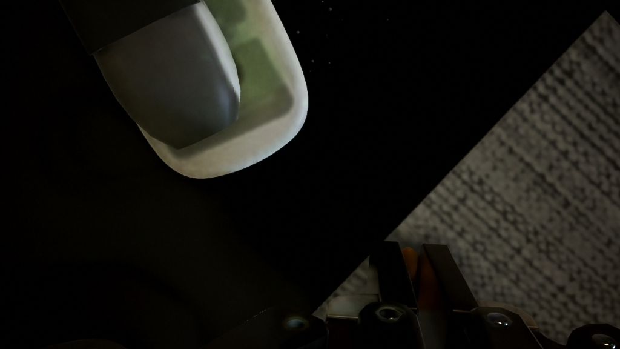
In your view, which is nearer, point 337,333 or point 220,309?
point 337,333

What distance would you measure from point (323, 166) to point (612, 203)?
80 millimetres

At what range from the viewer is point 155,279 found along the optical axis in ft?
0.596

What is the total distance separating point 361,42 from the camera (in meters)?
0.167

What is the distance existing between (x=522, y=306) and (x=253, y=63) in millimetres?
104

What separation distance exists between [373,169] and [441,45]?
37mm

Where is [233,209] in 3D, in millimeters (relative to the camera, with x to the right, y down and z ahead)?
(-21, 10, 177)

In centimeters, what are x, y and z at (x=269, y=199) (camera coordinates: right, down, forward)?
(-1.1, 0.7, 17.7)

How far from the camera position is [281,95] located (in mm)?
142

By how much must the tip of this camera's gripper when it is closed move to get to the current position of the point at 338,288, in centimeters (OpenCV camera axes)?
(-1.7, 0.5, 0.9)

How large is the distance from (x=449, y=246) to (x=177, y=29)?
0.105 m

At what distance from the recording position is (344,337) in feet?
0.413

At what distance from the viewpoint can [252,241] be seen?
179 mm

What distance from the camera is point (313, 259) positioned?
0.591 feet

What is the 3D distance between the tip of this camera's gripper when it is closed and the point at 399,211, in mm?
18

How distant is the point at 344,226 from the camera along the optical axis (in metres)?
0.178

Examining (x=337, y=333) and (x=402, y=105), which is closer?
(x=337, y=333)

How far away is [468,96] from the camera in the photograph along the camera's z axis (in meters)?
0.170

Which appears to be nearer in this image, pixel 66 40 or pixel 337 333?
pixel 337 333

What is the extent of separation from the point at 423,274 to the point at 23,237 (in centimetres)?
11.1

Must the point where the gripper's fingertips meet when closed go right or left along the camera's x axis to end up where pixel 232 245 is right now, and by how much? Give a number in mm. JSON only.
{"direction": "left", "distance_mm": 47}

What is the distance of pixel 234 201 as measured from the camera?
17.7 cm

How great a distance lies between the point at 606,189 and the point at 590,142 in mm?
14

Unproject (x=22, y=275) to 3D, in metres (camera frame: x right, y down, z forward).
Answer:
(-0.082, 0.029, 0.182)
